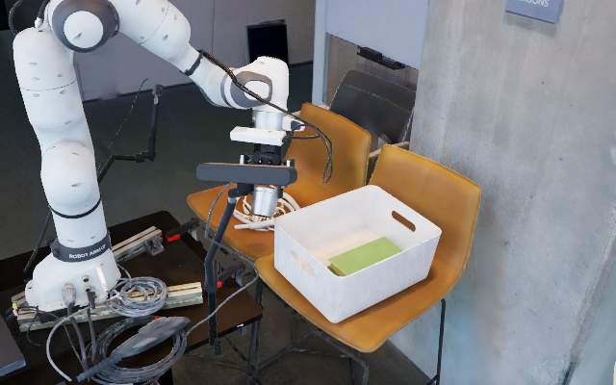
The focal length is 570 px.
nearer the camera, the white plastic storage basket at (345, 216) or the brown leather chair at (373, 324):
brown leather chair
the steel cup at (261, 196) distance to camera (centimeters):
145
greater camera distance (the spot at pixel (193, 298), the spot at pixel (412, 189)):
spot at pixel (412, 189)
